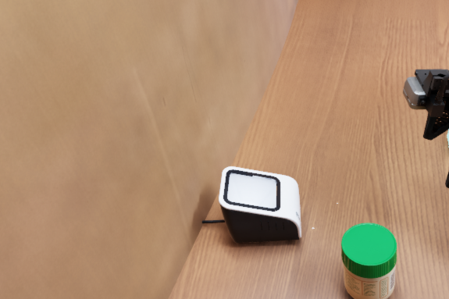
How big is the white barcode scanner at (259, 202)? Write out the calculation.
Actual span ≈ 10.3 cm
Edges: (258, 171), (261, 241)
Span in the image = sqrt((261 - 258)^2 + (241 - 171)^2) = 70 px
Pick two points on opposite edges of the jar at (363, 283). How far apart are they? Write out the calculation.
Actual span ≈ 6.3 cm
Edges: (344, 283), (395, 284)
Span in the image = sqrt((395 - 344)^2 + (284 - 283)^2) = 51 px
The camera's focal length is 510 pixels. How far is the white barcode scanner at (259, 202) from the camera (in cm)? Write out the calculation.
Distance from the camera = focal length * actual span / span in the image = 510 * 10.3 / 70 = 75.0 cm
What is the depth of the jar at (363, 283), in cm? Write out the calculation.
Distance from the camera = focal length * actual span / span in the image = 510 * 6.3 / 51 = 63.0 cm
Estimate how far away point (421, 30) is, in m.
1.190
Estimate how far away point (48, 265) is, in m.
0.476
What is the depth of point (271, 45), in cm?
111.2
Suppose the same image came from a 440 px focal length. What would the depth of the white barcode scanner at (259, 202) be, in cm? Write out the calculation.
Distance from the camera = focal length * actual span / span in the image = 440 * 10.3 / 70 = 64.7 cm
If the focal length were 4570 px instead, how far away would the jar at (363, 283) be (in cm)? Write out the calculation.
Distance from the camera = focal length * actual span / span in the image = 4570 * 6.3 / 51 = 564.5 cm
